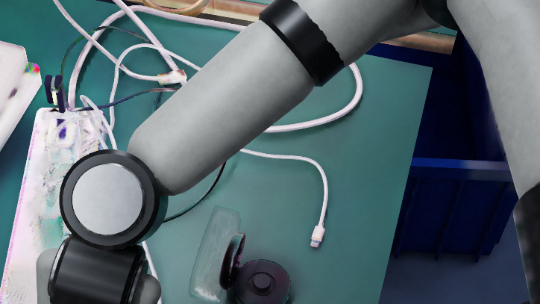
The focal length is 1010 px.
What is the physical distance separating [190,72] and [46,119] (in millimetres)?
177

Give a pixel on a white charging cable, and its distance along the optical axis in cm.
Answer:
[84, 99], 96.8 cm

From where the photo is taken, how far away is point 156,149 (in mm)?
641

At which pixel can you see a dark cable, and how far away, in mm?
(202,198), 1017 mm

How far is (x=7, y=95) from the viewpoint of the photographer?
1.035m

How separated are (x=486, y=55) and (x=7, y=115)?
0.598 m

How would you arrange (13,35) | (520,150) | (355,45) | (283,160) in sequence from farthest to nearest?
(13,35), (283,160), (355,45), (520,150)

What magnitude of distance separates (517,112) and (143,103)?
1.983 feet

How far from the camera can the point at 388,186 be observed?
3.425ft

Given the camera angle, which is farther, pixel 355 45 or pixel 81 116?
pixel 81 116

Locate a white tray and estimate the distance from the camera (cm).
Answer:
[19,99], 105.4 cm

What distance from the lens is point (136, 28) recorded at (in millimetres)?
1164

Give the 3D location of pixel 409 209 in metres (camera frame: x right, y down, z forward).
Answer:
(0.241, 0.100, 1.751)

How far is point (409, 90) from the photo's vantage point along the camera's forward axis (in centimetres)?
112.7

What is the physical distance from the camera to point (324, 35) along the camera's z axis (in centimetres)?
64.0

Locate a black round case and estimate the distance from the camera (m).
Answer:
(259, 290), 0.938 m

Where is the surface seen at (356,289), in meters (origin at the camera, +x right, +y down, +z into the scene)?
(0.083, 0.131, 0.967)

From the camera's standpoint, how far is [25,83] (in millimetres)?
1066

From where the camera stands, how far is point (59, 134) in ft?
3.215

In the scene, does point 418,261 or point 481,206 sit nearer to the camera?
point 481,206

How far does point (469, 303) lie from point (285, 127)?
2.911ft
